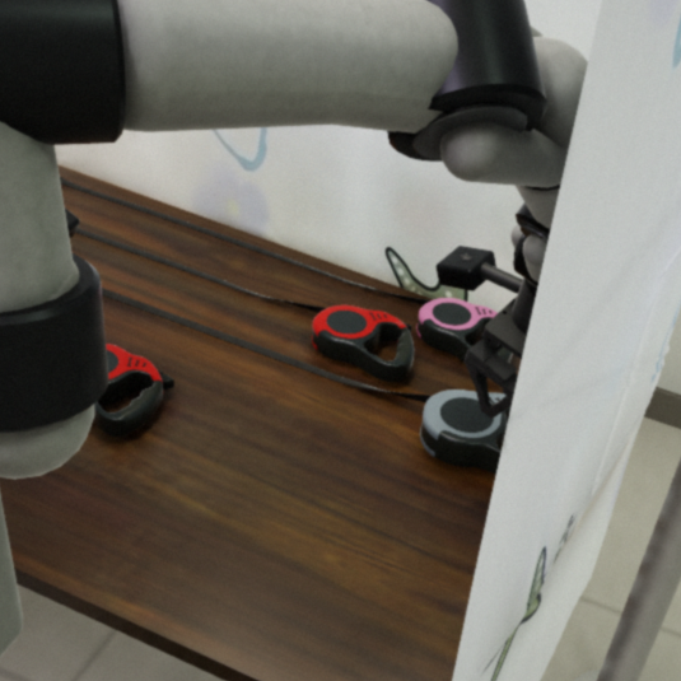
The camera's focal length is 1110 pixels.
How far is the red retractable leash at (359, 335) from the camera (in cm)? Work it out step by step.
Physical size ≈ 12.5 cm
Endpoints: (314, 317), (413, 358)
Size in pixels = sqrt((413 - 314)^2 + (358 - 317)^2) = 107 px
Distance from the camera = focal length * physical size / size in pixels = 1110 * 12.5 / 107 = 129.7 cm
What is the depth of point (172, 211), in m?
1.44
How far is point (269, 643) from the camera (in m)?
0.95
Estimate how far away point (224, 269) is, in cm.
136.2
